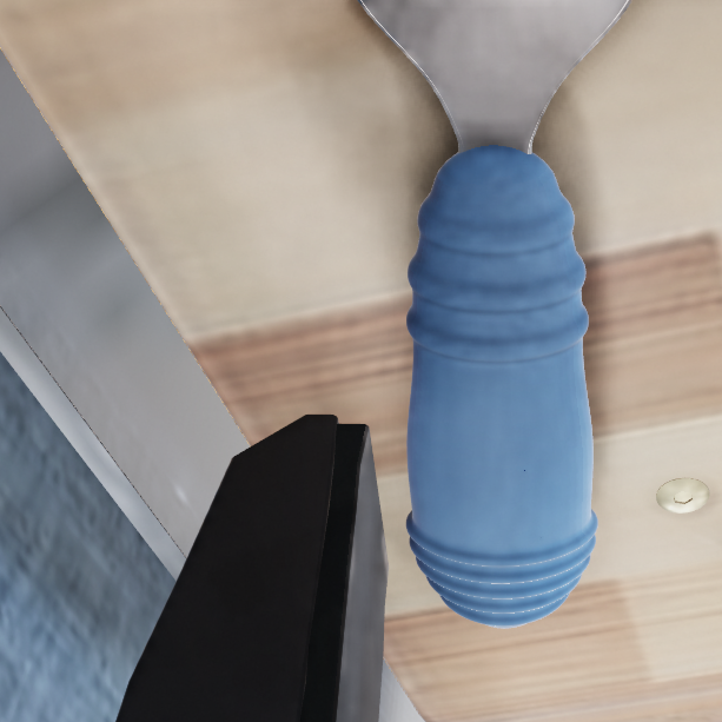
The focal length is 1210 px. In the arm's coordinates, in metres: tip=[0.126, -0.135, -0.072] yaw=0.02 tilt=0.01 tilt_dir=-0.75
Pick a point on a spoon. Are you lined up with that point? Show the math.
Spoon: at (497, 487)
Going straight down, the gripper lands at: (564, 371)
Error right in the picture ≈ -0.007 m
Error up in the picture ≈ -0.016 m
Picture right, in the arm's axes = (cos(yaw), sin(yaw)) = (cos(0.02), sin(0.02)) = (1.000, 0.020)
Picture up, in the arm's axes = (-sin(yaw), cos(yaw)) = (-0.020, 1.000)
Move = error right × picture right + error up × picture up = -0.007 × (1.000, 0.020) + (-0.016) × (-0.020, 1.000) = (-0.007, -0.016) m
New position = tip + move = (0.126, -0.135) + (-0.007, -0.016) = (0.119, -0.151) m
Distance to move = √((-0.007)² + (-0.016)²) = 0.017 m
Lined up (within 0.02 m)? 0.017 < 0.02, so yes
